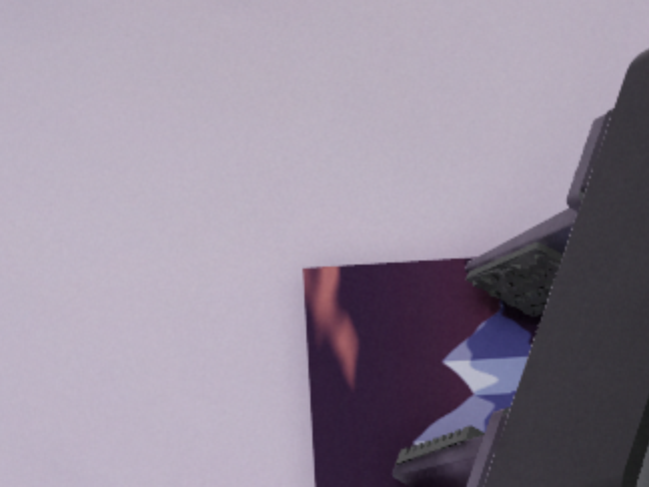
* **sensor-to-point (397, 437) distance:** 900 mm
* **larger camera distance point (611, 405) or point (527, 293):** point (527, 293)
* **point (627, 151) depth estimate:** 815 mm
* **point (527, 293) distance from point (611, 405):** 143 mm
